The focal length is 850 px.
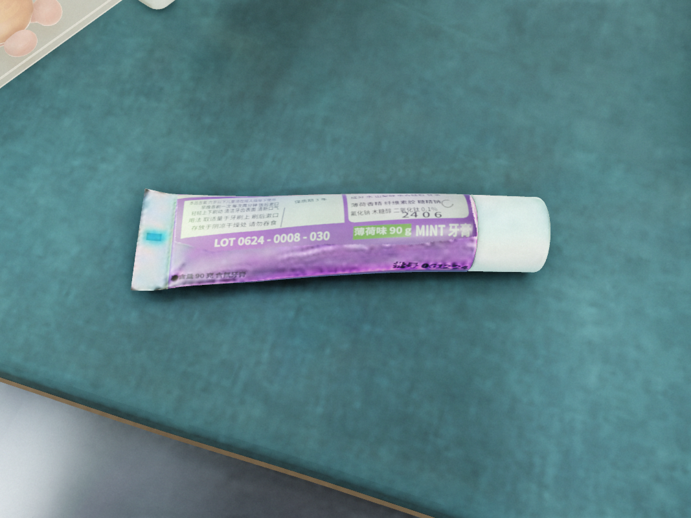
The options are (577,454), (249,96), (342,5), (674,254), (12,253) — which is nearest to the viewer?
(577,454)

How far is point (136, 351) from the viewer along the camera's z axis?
1.077ft

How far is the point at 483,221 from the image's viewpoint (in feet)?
1.11

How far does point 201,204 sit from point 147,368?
7.3cm

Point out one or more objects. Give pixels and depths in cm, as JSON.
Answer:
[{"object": "purple toothpaste tube", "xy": [231, 255], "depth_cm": 33.7}]

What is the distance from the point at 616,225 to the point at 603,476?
4.63 inches

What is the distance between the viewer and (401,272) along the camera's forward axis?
359mm

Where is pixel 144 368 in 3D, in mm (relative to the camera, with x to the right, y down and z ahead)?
(-78, 42, 325)

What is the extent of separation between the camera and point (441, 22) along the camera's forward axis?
44.3 cm

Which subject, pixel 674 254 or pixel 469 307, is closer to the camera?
pixel 469 307

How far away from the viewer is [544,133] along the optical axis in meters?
0.41

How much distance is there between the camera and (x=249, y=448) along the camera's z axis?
12.47 inches

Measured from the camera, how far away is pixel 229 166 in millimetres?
380

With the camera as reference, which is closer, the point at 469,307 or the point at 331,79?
the point at 469,307

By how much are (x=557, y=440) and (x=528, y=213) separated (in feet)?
0.29

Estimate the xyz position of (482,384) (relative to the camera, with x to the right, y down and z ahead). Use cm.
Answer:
(5.4, 4.9, 33.6)

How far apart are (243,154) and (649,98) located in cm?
20.5

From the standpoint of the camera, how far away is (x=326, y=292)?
0.35 meters
